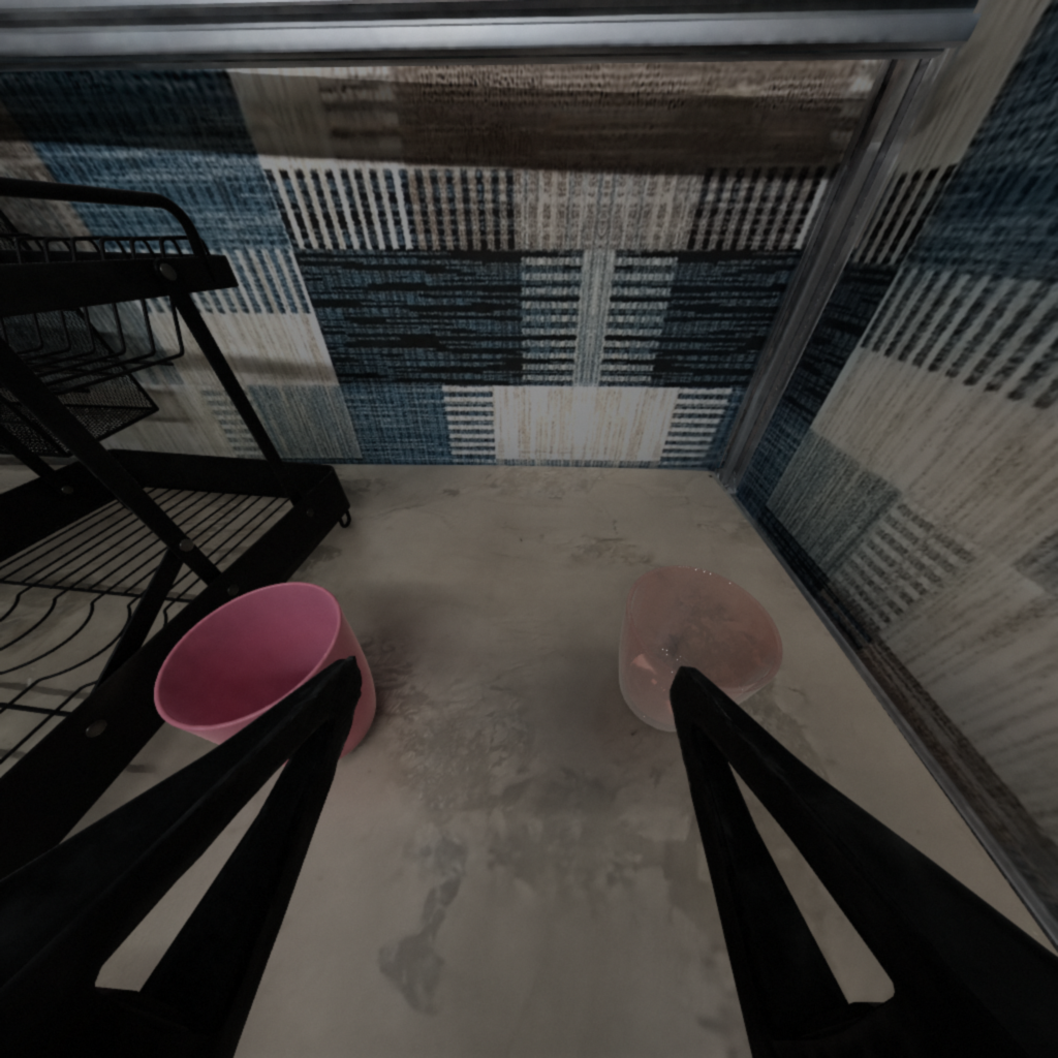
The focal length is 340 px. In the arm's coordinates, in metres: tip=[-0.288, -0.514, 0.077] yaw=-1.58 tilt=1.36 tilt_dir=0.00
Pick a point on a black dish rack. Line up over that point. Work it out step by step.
Black dish rack: at (40, 780)
Spot straight below the gripper: (522, 802)
Offset right in the image ≈ -0.235 m
Offset up in the image ≈ -0.007 m (measured parallel to the ground, though from here the point appears above the landing spot)
Image right, in the arm's axes = (cos(yaw), sin(yaw)) = (cos(-1.58), sin(-1.58)) = (-0.009, -1.000)
Image up, in the arm's axes = (-sin(yaw), cos(yaw)) = (1.000, -0.009)
Move = offset right × image right + offset up × image up = -0.235 × (-0.009, -1.000) + (-0.007) × (1.000, -0.009) = (-0.005, 0.235) m
New position = tip + move = (-0.288, -0.514) + (-0.005, 0.235) = (-0.293, -0.279) m
Distance to move = √((-0.005)² + 0.235²) = 0.235 m
Lined up before the move (within 0.02 m)? 0.235 ≥ 0.02, so no
